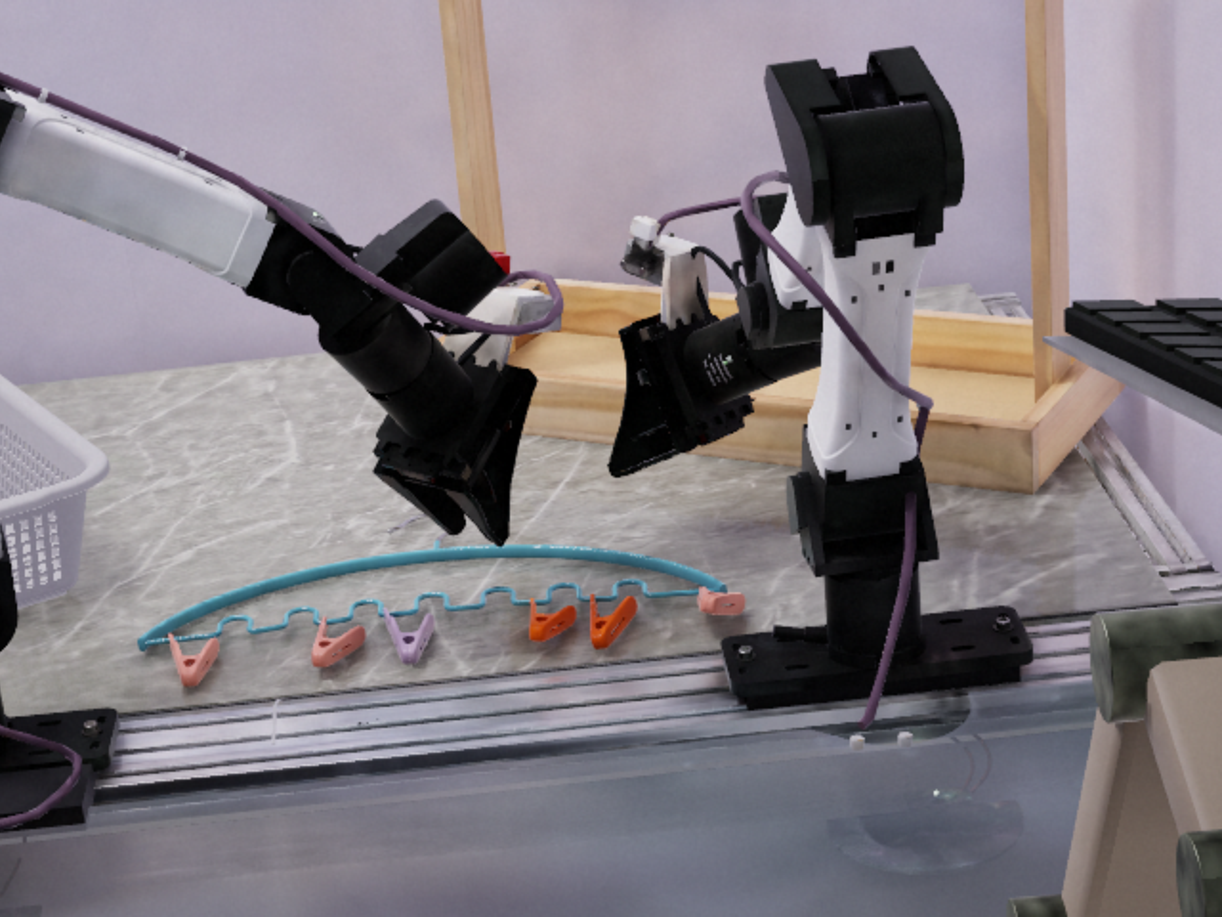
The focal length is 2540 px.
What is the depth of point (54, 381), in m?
2.388
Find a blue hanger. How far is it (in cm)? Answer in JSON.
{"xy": [545, 625], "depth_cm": 175.4}
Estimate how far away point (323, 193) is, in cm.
234.3
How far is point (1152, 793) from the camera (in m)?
0.716
